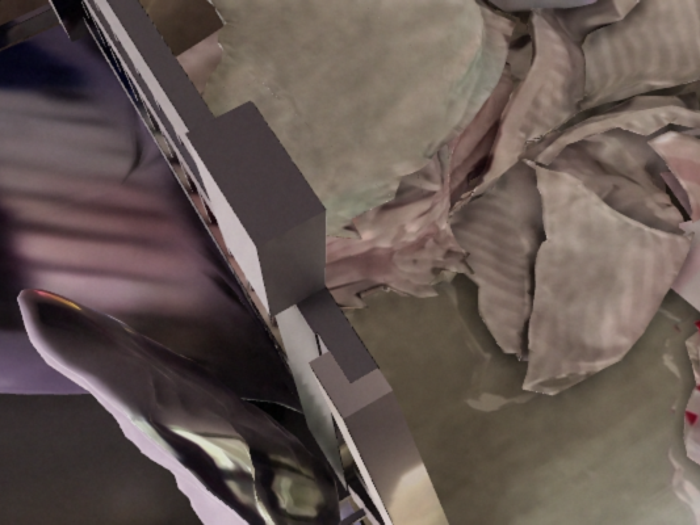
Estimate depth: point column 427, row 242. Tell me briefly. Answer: Somewhere near 22.4 inches.
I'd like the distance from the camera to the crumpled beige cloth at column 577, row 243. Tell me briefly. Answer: Estimated at 23.3 inches.
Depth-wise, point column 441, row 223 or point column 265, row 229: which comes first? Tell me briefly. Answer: point column 265, row 229
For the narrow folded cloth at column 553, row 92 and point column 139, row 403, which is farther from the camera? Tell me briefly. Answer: The narrow folded cloth at column 553, row 92.
